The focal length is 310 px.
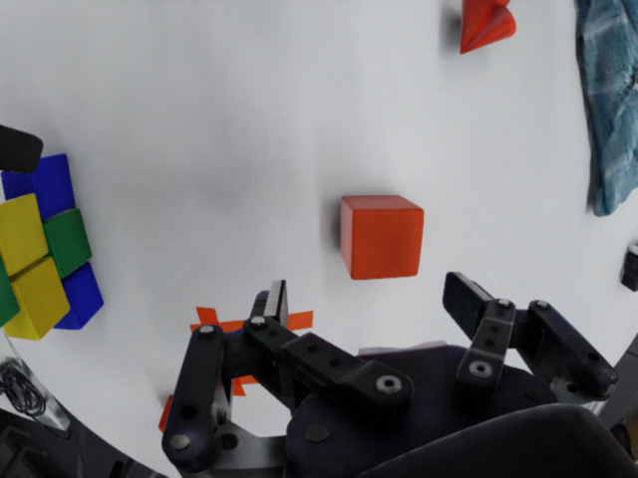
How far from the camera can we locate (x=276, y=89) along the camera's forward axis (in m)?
0.21

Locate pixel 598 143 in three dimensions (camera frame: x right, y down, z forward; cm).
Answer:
(30.0, -10.2, 22.2)

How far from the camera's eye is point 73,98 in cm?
18.8

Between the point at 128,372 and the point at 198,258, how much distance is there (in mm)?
187

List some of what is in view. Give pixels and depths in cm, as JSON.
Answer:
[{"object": "yellow cube", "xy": [23, 249], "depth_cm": 14.9}, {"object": "green cube", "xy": [73, 255], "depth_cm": 20.6}, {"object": "red cube", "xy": [380, 250], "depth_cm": 19.9}]

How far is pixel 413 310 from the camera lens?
0.28 metres

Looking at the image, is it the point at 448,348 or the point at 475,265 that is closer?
the point at 448,348

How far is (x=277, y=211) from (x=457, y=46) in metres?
0.20

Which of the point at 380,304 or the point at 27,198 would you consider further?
the point at 380,304

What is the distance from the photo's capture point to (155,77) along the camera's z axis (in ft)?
0.64

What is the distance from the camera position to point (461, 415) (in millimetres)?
64

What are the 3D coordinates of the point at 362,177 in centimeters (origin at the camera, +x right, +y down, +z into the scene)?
(3.4, -4.8, 23.4)

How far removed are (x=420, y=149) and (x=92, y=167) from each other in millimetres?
278

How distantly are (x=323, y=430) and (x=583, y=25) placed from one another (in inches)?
15.98

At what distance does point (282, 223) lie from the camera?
241mm

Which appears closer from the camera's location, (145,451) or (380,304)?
(380,304)

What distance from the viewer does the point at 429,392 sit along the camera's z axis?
0.240ft

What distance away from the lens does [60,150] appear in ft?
0.66
